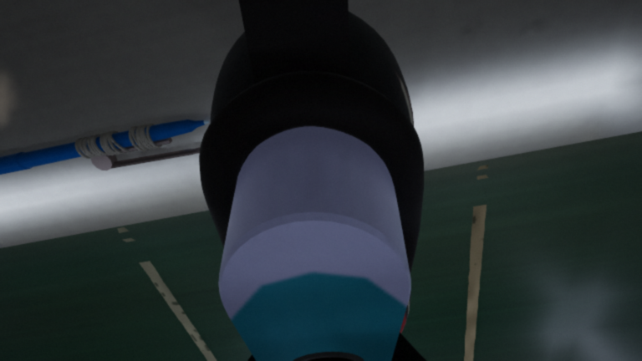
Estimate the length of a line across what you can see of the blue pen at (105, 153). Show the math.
True size ≈ 2.5 cm
Endpoints: (102, 133), (108, 169)
Size in the image = √((108 - 102)² + (169 - 133)²) = 36 px
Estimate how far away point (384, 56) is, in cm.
6.8
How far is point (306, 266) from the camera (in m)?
0.032
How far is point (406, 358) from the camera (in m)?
0.070
